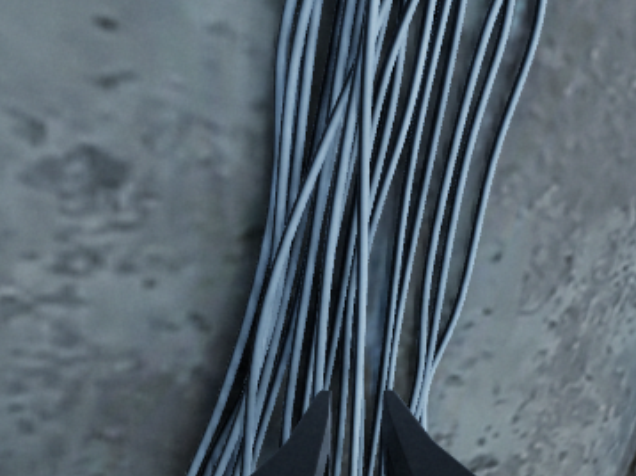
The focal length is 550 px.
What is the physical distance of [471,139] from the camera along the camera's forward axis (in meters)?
0.185

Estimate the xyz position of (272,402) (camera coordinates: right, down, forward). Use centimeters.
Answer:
(-1.5, 5.5, 19.2)

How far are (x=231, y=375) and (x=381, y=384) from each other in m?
0.060

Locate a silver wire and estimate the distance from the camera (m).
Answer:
(317, 372), 0.179 m

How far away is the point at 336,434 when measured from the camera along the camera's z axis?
0.693 ft

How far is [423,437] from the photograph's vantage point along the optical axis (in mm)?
117

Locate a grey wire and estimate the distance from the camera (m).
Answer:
(377, 100), 0.162 m

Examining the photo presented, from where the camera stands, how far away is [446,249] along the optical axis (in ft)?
0.651

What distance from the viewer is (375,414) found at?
0.215 metres

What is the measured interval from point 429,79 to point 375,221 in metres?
0.048

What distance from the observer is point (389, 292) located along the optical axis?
196 millimetres

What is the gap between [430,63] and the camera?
0.551ft

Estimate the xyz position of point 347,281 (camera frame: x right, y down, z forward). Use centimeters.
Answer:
(1.0, 1.4, 18.4)

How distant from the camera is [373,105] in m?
0.163

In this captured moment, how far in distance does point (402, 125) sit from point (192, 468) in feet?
0.425

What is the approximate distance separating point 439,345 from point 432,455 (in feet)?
0.365

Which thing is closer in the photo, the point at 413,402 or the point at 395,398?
the point at 395,398

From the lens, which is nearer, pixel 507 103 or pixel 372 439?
pixel 507 103

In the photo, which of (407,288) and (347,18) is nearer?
(347,18)
